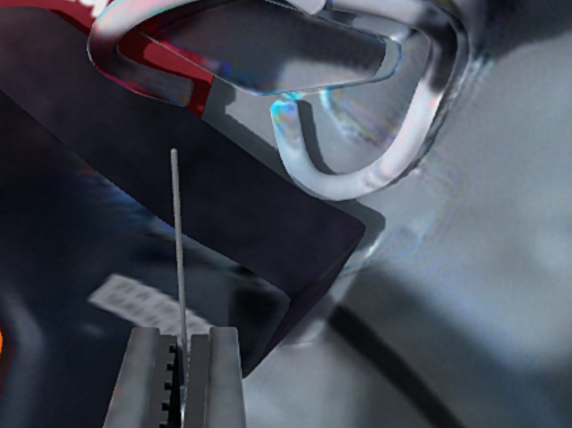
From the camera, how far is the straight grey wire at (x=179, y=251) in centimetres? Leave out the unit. 12
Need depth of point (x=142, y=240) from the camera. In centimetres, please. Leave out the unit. 16
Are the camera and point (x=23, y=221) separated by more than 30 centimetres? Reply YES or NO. NO
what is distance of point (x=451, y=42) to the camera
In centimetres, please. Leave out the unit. 17
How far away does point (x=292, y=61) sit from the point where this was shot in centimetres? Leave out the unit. 17
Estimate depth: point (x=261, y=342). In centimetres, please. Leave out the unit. 17
